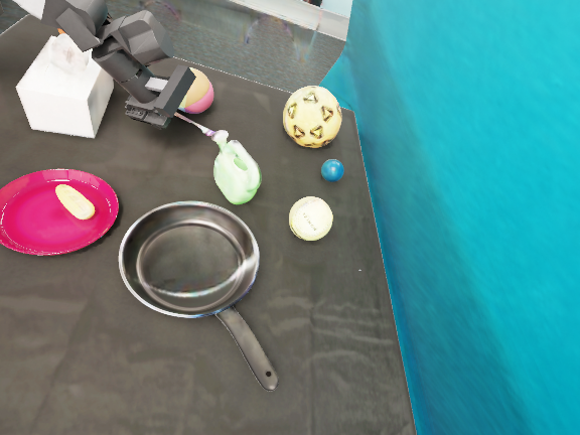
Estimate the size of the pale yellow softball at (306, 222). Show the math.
Physical size ≈ 9.2 cm
Endpoints: (295, 234), (326, 203)
Size in the image = √((326 − 295)² + (234 − 203)²) = 44 px
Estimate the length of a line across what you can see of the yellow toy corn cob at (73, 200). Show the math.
Physical size ≈ 8.3 cm
Endpoints: (58, 185), (90, 217)
Size in the image = √((90 − 58)² + (217 − 185)²) = 45 px
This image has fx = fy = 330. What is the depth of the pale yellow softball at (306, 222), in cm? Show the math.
Distance = focal length × physical size / size in the image = 330 × 9.2 / 44 = 69.0 cm
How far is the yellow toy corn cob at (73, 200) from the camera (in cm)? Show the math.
Distance = focal length × physical size / size in the image = 330 × 8.3 / 45 = 60.9 cm
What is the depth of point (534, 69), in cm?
40.5
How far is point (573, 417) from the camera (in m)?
0.301
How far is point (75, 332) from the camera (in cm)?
48.6
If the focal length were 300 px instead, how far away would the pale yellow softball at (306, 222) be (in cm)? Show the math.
Distance = focal length × physical size / size in the image = 300 × 9.2 / 44 = 62.7 cm
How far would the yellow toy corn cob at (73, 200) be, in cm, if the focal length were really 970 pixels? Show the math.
Distance = focal length × physical size / size in the image = 970 × 8.3 / 45 = 178.9 cm
